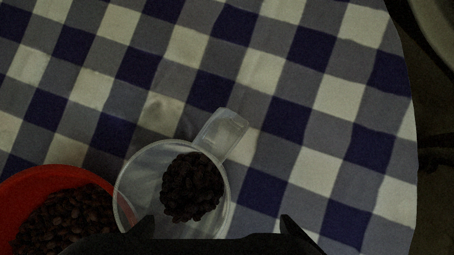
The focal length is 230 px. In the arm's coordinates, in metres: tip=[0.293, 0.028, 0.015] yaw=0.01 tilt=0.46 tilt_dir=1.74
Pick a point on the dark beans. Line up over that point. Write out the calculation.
Dark beans: at (190, 187)
Going straight down, the gripper lands at: (225, 199)
Error right in the picture ≈ -0.033 m
Error up in the picture ≈ 0.008 m
Picture right, in the arm's axes = (cos(yaw), sin(yaw)) = (cos(0.01), sin(0.01)) = (1.000, 0.010)
Picture up, in the arm's axes = (-sin(yaw), cos(yaw)) = (-0.010, 1.000)
Move = error right · picture right + error up · picture up = -0.033 · (1.000, 0.010) + 0.008 · (-0.010, 1.000) = (-0.033, 0.008) m
New position = tip + move = (0.293, 0.028) + (-0.033, 0.008) = (0.260, 0.036) m
Length of the move = √((-0.033)² + 0.008²) = 0.034 m
Lined up already (within 0.02 m)? 0.034 ≥ 0.02, so no
